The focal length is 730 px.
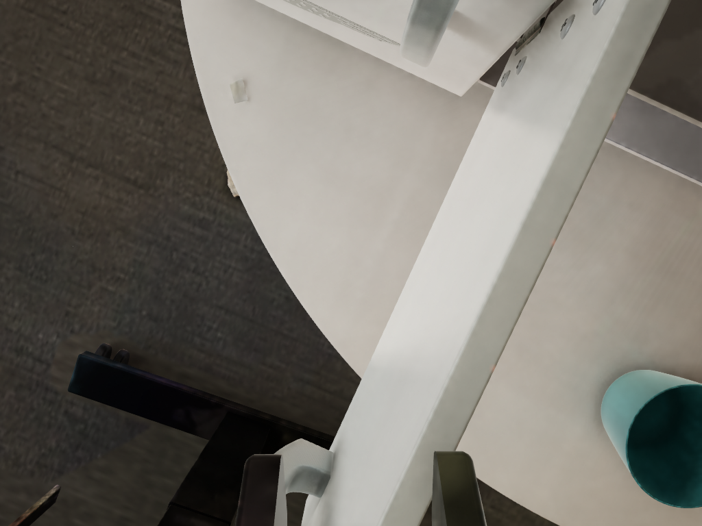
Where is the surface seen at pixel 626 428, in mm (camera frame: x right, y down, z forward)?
(170, 102, 448)

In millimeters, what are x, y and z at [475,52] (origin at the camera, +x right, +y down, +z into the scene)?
(57, -96, 331)

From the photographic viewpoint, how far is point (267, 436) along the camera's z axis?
1164mm

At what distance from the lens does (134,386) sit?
1192 millimetres

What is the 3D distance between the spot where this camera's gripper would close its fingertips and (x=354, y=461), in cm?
12.3

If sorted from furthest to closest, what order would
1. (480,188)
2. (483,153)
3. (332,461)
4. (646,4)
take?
(332,461)
(483,153)
(480,188)
(646,4)

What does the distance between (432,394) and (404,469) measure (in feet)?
0.06

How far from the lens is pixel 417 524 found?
0.17 m

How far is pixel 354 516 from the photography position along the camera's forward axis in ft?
0.68

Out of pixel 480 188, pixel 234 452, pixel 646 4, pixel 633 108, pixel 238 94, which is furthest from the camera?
pixel 234 452

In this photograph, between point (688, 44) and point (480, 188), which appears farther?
point (688, 44)

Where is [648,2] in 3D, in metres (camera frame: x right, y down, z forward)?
(0.064, -0.056, 0.157)

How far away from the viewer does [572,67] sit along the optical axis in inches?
7.20

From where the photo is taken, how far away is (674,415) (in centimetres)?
52.3

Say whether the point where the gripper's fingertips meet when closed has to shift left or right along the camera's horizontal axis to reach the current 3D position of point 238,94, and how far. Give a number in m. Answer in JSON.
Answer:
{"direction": "left", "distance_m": 0.080}

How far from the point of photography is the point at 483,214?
0.22m

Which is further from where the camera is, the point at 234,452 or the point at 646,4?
the point at 234,452

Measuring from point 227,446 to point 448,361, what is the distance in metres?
0.93

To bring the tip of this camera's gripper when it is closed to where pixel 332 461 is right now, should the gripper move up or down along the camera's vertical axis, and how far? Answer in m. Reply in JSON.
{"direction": "down", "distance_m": 0.046}

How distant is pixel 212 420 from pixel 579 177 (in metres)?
1.11

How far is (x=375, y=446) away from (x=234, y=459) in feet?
2.74

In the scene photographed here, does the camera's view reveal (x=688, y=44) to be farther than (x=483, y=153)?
Yes

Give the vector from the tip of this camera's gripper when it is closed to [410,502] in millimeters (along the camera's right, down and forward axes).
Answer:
(13, 15, 36)

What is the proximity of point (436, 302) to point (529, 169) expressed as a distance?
2.56 inches

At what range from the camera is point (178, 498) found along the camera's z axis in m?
0.85

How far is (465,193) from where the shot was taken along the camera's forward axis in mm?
276

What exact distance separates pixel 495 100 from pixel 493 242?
0.487 ft
